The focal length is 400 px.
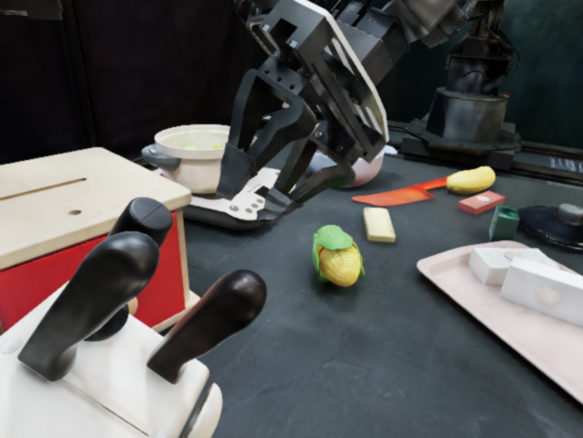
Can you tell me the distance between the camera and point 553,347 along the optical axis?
31.8cm

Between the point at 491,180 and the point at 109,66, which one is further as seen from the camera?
the point at 491,180

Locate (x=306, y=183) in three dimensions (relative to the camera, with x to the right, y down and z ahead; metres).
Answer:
(0.012, -0.027, 0.304)

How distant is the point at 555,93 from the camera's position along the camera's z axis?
32.04 inches

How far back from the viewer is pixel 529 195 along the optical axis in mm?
613

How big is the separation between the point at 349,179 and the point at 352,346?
0.428 feet

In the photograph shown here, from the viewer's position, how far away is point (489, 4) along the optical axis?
0.919 ft

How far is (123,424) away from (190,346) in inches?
1.21

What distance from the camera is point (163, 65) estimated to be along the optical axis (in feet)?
2.10

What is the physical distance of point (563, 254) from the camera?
0.46 m

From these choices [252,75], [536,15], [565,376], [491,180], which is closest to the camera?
[252,75]

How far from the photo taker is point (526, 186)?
2.127 feet

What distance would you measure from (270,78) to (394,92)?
2.611ft

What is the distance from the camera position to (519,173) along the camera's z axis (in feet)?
2.27

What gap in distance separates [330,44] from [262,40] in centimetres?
11.3

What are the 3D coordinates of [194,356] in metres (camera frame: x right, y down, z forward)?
(-0.033, 0.047, 0.135)

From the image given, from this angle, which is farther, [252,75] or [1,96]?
[1,96]
